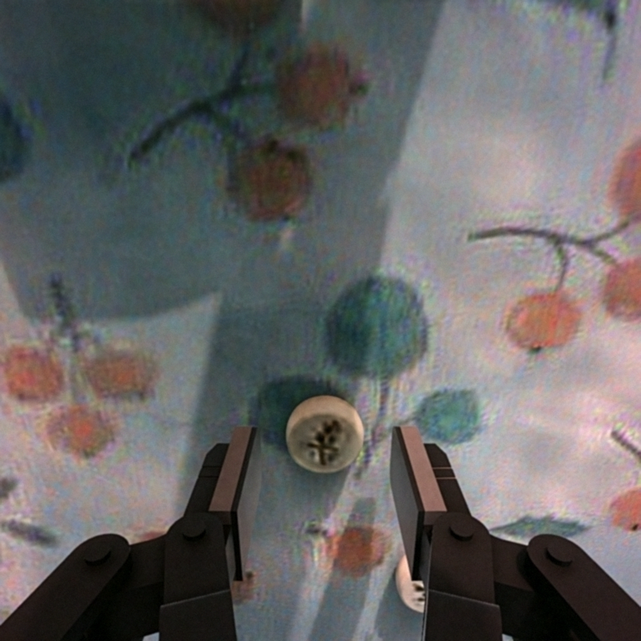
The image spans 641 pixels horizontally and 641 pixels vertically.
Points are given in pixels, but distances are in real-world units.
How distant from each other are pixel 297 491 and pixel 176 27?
144 millimetres

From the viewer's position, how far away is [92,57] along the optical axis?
11.9cm

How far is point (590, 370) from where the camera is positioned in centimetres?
15.3

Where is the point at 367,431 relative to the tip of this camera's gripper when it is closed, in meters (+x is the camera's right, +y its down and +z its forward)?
(0.014, -0.005, 0.016)

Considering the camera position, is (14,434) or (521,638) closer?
(521,638)

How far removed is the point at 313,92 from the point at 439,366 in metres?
0.087

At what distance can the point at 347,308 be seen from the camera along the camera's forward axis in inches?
5.66

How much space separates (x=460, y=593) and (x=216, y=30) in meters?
0.134

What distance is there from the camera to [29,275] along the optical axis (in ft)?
0.459

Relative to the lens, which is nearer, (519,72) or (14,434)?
(519,72)

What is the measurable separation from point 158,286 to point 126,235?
1.7 centimetres

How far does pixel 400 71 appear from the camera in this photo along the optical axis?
0.398ft

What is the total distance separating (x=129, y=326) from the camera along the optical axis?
147 mm

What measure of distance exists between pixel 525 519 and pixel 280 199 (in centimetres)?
14.3

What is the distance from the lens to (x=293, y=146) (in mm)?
128

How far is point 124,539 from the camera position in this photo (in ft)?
0.333

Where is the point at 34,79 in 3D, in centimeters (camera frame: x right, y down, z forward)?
(-7.2, -6.0, 12.1)

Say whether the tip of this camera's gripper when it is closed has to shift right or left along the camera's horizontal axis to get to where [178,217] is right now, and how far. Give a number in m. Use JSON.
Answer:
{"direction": "left", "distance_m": 0.041}

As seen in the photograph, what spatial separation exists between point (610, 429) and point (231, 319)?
129 mm

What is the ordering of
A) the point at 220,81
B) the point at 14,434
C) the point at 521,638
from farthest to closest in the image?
1. the point at 14,434
2. the point at 220,81
3. the point at 521,638

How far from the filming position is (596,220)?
0.134m

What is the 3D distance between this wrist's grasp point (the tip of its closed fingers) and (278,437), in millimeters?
24

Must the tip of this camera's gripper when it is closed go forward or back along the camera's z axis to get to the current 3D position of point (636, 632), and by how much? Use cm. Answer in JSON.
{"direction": "back", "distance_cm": 6.1}

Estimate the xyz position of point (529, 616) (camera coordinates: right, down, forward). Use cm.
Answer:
(4.3, 6.0, 9.8)

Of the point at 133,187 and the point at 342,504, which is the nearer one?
the point at 133,187

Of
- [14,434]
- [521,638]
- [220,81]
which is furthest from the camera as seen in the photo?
[14,434]

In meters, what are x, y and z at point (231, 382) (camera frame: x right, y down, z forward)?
(-0.029, 0.020, 0.154)
